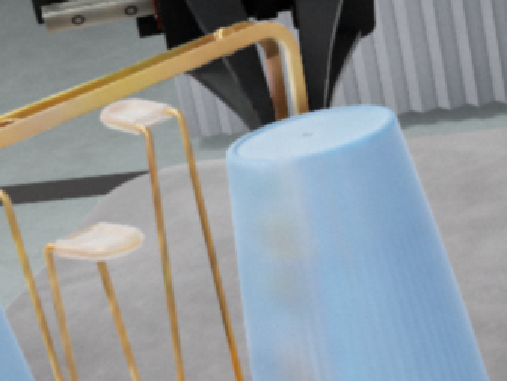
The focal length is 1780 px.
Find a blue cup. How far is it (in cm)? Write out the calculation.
Pixel: (341, 286)
Endpoints: (246, 330), (449, 262)
Size in the image = sqrt((449 - 246)^2 + (330 - 262)^2) = 214 px
Real size: about 7.0 cm
Distance from the camera = focal length * real size / size in the image = 1780 * 7.0 / 214 = 58.2 cm
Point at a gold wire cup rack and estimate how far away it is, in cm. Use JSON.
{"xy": [127, 238], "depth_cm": 52.0}
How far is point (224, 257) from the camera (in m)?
0.96
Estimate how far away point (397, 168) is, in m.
0.56
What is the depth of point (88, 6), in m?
0.66
